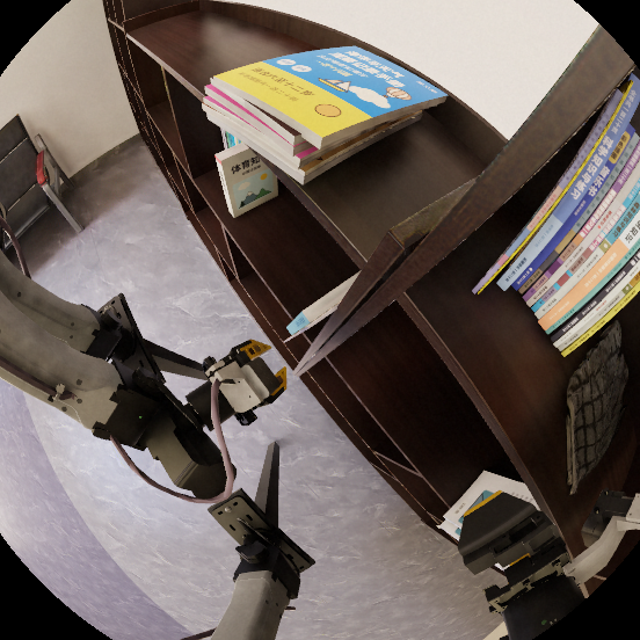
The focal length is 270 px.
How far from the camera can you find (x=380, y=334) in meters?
0.62

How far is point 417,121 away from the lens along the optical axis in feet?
0.99

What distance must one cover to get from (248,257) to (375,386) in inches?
16.30

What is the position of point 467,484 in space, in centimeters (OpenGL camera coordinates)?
(37.7, -42.9, -54.3)

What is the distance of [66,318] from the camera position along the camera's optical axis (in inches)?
8.93

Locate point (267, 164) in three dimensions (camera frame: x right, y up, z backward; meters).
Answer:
(-0.057, 0.165, -0.253)

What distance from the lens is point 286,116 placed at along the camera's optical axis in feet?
0.58

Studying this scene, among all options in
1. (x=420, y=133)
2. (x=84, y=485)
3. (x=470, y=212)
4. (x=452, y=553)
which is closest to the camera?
(x=470, y=212)

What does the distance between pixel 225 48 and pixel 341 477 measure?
1.71 meters

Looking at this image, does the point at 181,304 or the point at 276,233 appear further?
the point at 181,304

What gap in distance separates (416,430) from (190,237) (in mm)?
1614

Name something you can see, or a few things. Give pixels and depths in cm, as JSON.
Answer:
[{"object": "pink book", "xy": [220, 99], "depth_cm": 20.5}, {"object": "blue yellow book", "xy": [326, 100], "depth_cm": 18.8}, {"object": "multicoloured book", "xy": [526, 230], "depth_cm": 14.9}, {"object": "orange book", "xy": [602, 270], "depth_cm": 14.5}, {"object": "gray checked cloth", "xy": [602, 423], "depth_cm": 18.7}]

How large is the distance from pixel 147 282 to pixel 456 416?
1.67 metres

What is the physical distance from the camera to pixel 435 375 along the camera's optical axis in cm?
61.0

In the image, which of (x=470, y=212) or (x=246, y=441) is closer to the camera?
(x=470, y=212)

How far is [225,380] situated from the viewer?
0.894 ft

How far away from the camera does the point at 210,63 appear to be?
295 mm

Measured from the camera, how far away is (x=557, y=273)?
0.19 meters
